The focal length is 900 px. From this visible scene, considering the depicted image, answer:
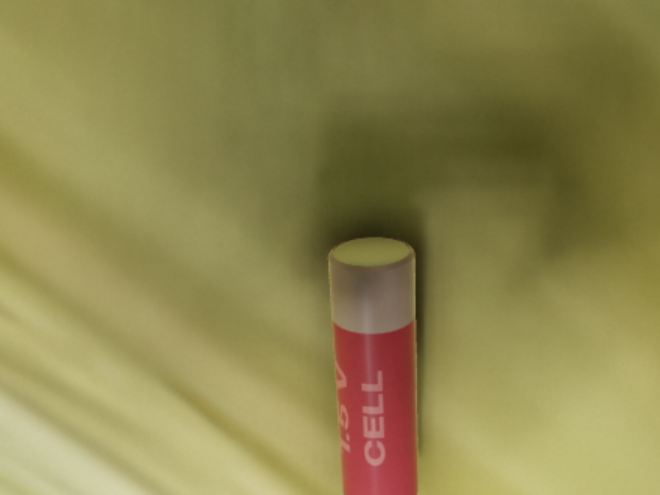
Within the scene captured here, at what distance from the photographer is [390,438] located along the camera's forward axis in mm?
157

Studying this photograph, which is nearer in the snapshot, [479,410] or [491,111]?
[491,111]

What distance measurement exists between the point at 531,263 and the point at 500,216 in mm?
11

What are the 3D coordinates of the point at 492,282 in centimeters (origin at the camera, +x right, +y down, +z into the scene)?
(2.9, 0.6, 16.0)

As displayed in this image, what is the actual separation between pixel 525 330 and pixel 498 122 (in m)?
0.039

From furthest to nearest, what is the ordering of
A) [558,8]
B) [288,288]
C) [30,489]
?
[30,489] → [288,288] → [558,8]

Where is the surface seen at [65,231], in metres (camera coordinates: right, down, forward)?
(-0.047, -0.003, 0.159)

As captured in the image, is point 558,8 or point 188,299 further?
point 188,299

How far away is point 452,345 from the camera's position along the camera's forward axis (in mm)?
165

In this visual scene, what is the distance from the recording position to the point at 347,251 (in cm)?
15.1

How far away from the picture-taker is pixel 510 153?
150 mm

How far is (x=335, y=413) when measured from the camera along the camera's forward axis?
17.2 centimetres

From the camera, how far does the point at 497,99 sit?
147 mm

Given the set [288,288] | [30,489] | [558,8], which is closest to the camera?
[558,8]

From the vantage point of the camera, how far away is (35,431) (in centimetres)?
17.6

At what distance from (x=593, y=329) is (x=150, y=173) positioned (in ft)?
0.272

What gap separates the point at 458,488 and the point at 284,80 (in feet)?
0.285

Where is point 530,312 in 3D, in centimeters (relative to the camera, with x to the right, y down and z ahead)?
(3.6, 1.2, 16.2)

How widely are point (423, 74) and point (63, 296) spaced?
76mm

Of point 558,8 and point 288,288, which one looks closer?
point 558,8

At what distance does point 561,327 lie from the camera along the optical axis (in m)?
0.162

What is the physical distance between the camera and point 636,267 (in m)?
0.157
